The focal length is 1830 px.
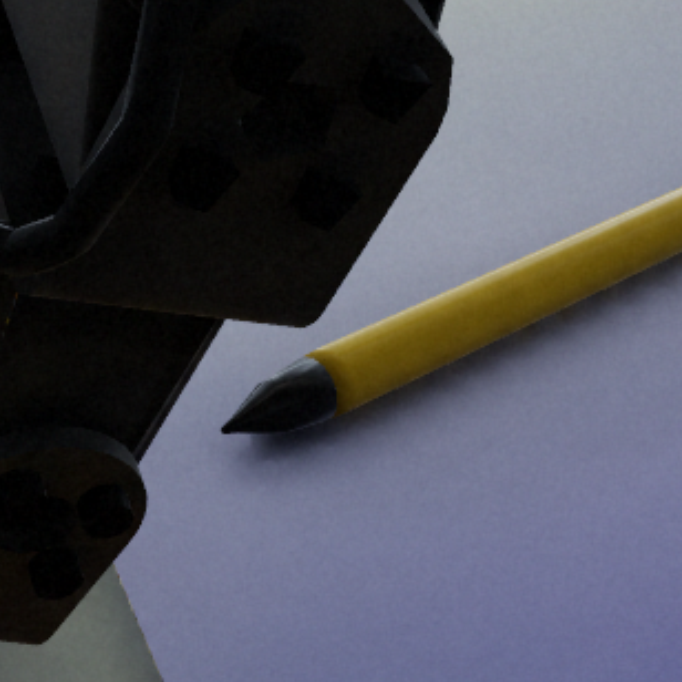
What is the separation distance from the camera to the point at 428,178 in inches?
11.65

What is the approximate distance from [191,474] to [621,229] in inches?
3.12

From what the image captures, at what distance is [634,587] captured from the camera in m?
0.197

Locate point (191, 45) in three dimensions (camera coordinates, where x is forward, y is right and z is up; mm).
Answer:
(100, -8, 16)

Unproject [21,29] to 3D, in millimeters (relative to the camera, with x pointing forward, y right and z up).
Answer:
(123, -22, 21)

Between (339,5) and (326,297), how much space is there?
0.024m

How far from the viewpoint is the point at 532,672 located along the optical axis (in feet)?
0.604

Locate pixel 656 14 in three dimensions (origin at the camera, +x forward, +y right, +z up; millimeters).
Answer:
(374, 64, 66)

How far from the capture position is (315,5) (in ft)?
0.331

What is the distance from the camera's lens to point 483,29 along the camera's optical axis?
364mm

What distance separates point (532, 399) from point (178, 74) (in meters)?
0.140

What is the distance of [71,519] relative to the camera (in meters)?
0.133

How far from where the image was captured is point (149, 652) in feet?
0.622

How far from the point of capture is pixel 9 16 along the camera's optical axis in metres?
0.126

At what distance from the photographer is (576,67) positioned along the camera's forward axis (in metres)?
0.345
